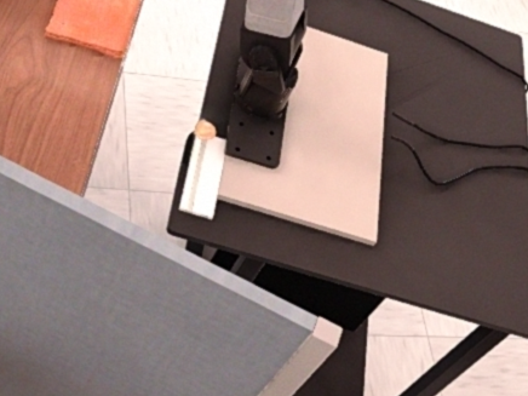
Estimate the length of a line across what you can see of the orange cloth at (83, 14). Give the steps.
Actual span ≈ 9.9 cm
Endpoints: (54, 7), (131, 28)
Span in pixels = √((131 − 54)² + (28 − 7)²) = 80 px
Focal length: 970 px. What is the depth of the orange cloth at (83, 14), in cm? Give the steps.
Depth = focal length × actual span ÷ span in pixels = 970 × 9.9 ÷ 80 = 120.0 cm
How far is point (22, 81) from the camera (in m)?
1.145
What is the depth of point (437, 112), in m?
1.365
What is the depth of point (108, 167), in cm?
197.9
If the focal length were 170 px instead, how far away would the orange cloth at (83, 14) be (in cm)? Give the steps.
Depth = focal length × actual span ÷ span in pixels = 170 × 9.9 ÷ 80 = 21.0 cm
